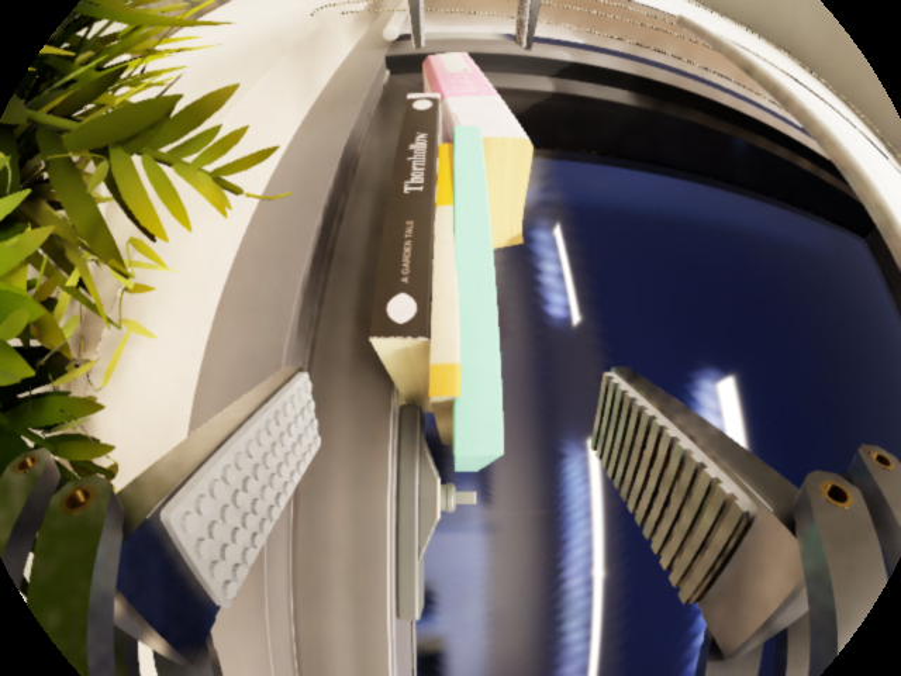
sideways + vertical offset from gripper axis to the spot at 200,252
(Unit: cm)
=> Left 14.2 cm, then up 4.5 cm
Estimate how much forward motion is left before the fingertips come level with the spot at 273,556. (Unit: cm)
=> 1.0 cm
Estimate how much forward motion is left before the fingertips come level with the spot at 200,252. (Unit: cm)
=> 7.9 cm
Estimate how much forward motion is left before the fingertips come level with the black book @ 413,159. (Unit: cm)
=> 10.9 cm
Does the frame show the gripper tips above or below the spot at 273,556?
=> Above
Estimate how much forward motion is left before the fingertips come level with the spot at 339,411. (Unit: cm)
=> 7.8 cm
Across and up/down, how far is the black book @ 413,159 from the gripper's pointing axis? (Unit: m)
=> Left 0.022 m, then up 0.089 m
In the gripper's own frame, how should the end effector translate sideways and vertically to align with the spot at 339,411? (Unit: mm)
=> Left 62 mm, then down 45 mm
